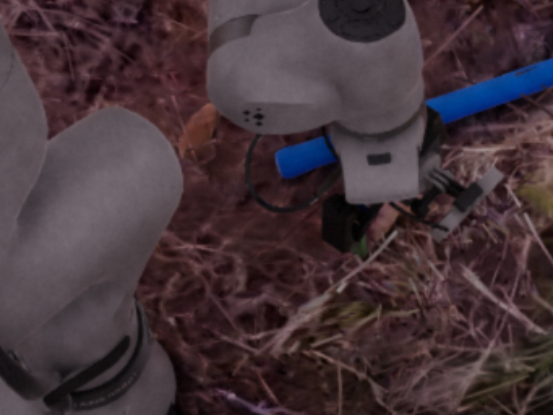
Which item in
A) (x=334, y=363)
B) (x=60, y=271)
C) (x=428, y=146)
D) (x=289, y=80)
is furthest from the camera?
(x=334, y=363)

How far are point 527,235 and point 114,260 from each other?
1.607 ft

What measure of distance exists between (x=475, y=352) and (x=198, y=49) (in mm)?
452

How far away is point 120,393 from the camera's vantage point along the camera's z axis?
1.77 meters

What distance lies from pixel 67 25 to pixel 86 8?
0.085 feet

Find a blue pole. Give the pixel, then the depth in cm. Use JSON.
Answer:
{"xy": [545, 70], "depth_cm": 198.1}

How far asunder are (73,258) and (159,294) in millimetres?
390

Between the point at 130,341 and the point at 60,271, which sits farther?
the point at 130,341

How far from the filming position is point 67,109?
2039mm

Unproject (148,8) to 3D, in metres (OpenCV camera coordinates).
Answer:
(-0.131, -0.204, 2.082)

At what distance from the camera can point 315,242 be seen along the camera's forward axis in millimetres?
1947

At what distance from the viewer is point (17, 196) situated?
1.49 m

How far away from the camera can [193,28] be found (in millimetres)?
2073

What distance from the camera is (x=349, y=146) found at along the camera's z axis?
1734mm

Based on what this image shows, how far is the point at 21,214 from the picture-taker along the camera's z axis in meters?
1.55

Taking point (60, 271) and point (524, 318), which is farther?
point (524, 318)

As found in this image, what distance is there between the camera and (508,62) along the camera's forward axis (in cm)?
203.0

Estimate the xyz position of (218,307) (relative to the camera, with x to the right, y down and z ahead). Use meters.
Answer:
(-0.055, 0.095, 1.933)
